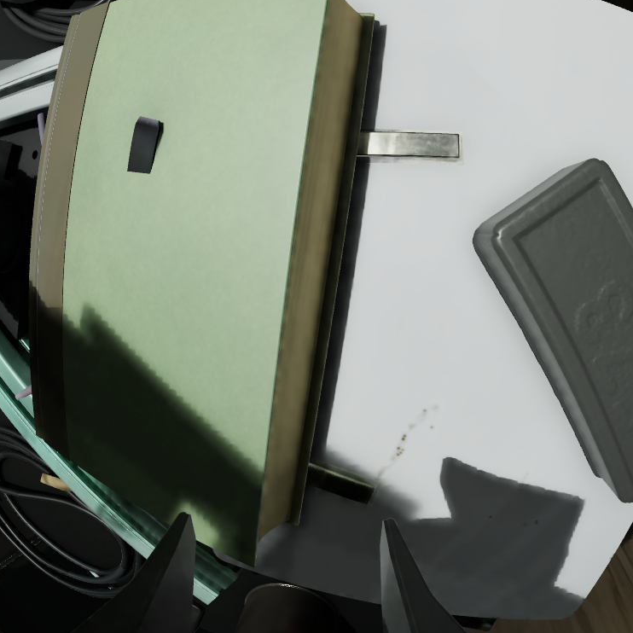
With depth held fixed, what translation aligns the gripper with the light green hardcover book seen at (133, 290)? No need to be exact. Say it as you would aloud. Left by six centimetres; up by five centimetres
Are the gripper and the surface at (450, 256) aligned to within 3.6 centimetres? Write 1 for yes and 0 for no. 0
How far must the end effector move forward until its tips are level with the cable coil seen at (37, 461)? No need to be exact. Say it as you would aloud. Fifteen centimetres
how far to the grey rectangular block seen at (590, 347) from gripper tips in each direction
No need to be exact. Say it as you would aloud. Right by ten centimetres; up by four centimetres; forward by three centimetres
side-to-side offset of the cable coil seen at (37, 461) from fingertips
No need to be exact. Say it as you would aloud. Left by twenty-two centimetres
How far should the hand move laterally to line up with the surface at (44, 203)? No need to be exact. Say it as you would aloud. Left by twelve centimetres
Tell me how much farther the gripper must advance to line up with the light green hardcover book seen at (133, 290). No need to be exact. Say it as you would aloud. Five centimetres
